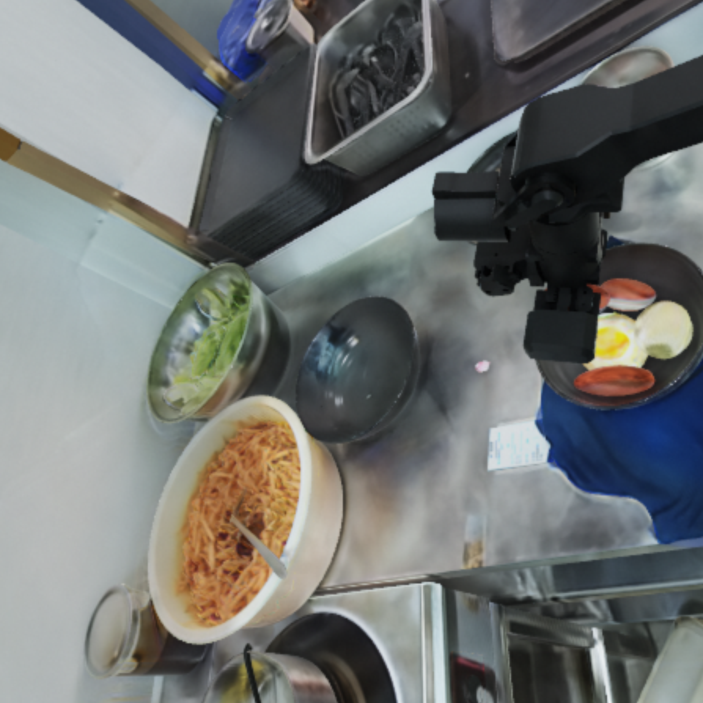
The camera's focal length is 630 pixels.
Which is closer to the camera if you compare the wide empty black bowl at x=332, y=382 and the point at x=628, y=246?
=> The point at x=628, y=246
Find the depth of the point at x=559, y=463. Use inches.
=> 29.0 inches
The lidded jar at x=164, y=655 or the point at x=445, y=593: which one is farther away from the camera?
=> The lidded jar at x=164, y=655
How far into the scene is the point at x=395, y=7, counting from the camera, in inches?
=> 43.9 inches
